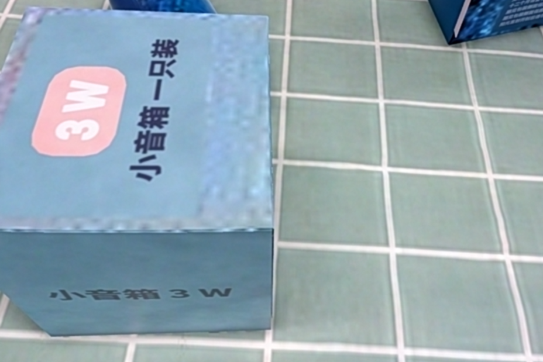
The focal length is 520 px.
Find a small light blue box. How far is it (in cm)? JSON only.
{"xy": [179, 173], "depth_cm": 12.2}
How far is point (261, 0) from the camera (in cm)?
28.2
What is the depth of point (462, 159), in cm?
23.5
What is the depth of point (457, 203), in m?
0.22
